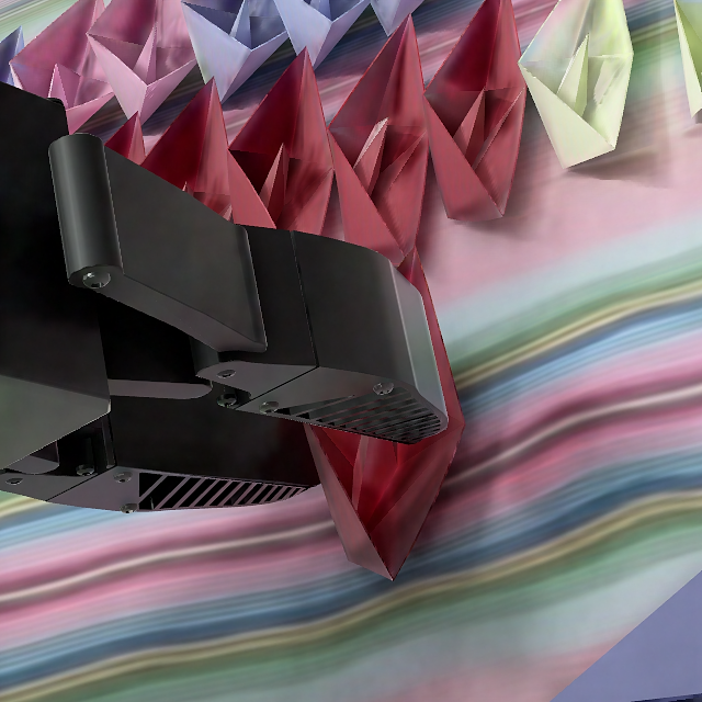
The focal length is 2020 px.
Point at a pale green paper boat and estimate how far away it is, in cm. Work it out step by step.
Location: (558, 60)
Opposite edges: (532, 95), (632, 58)
Span in the image = √((632 - 532)² + (95 - 58)²) = 107 px
True span ≈ 2.7 cm
Depth = focal length × true span / span in the image = 2020 × 2.7 / 107 = 51.0 cm
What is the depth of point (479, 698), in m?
0.373
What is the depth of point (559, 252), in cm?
47.6
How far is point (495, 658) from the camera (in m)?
0.380
